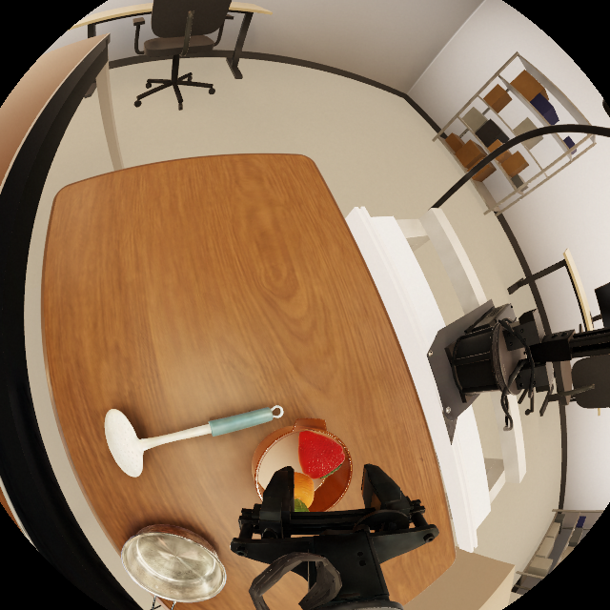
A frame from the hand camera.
distance from camera to the silver metal pan at column 176, row 547?
A. 134 mm
B. 291 mm
A
For this image, is the camera closer to pixel column 501, row 387 or not, when compared with the white kitchen utensil at column 130, row 446?
A. No
B. Yes
A
Could you estimate how far pixel column 372, row 414 is from the camera?
A. 250 mm
B. 124 mm
A
